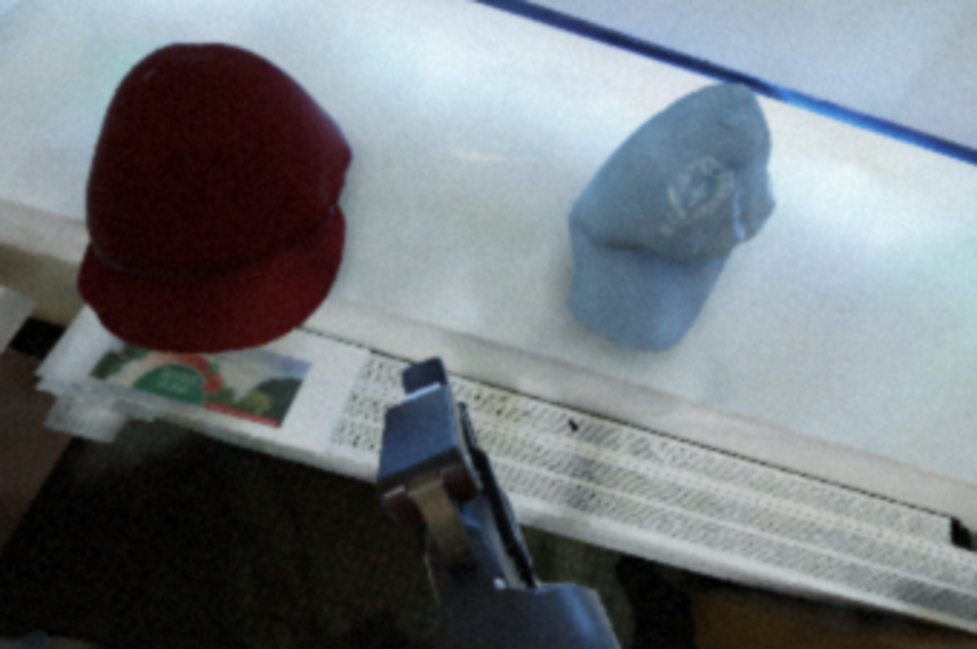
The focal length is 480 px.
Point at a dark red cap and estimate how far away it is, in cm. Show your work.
Location: (251, 156)
Opposite edges: (202, 352), (231, 43)
Size in pixels = √((231 − 202)² + (352 − 43)²) = 310 px
Actual size ≈ 22.9 cm
Depth = focal length × actual size / size in pixels = 480 × 22.9 / 310 = 35.5 cm
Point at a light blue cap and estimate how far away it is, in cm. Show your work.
Location: (624, 282)
Opposite edges: (587, 327), (755, 95)
Size in pixels = √((755 − 587)² + (327 − 95)²) = 286 px
Actual size ≈ 23.1 cm
Depth = focal length × actual size / size in pixels = 480 × 23.1 / 286 = 38.8 cm
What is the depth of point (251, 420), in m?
0.499
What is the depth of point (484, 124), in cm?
48.7
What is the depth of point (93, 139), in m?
0.413
